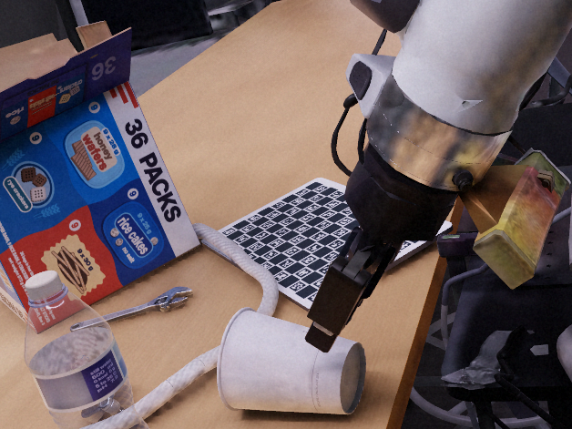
the clear plastic bottle seen at (101, 407) depth estimate = 0.627 metres
the white cup seen at (273, 359) camera distance = 0.693 metres
the surface at (314, 232) z distance from camera = 1.034 metres
lens-to-white flexible tube seen at (229, 245) distance = 1.039 metres
camera range to the cardboard snack box seen at (23, 110) = 0.915 metres
the surface at (293, 271) depth (from camera) = 0.959 metres
